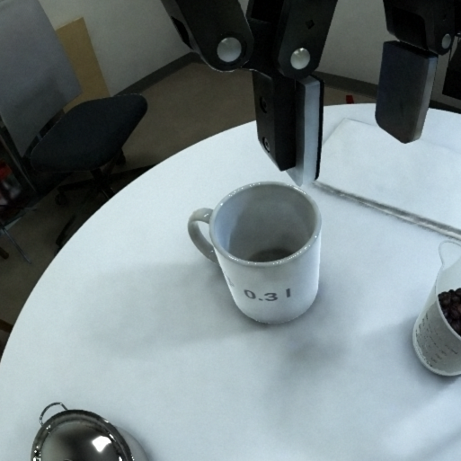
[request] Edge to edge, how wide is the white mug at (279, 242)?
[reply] About 8.6 centimetres
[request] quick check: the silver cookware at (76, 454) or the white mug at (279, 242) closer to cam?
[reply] The silver cookware
